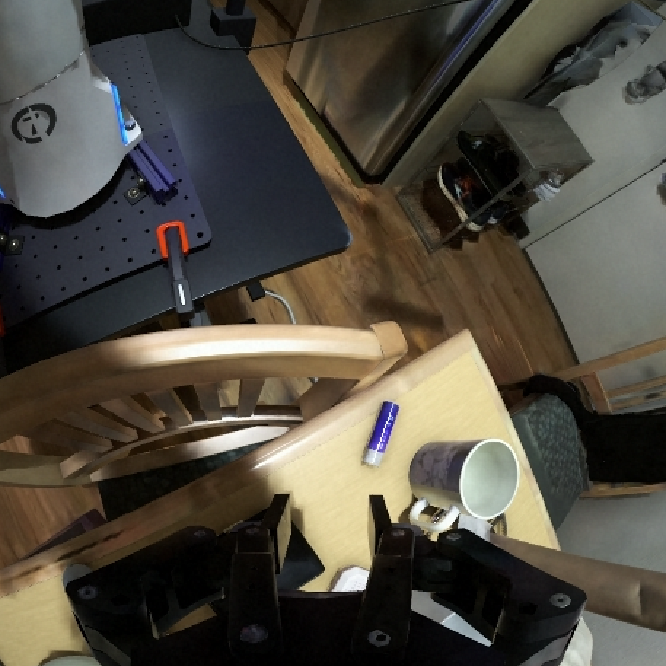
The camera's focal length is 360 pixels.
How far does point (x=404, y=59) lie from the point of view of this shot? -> About 33.4 inches
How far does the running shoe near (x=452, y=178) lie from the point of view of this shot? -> About 48.2 inches
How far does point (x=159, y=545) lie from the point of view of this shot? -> About 3.6 inches
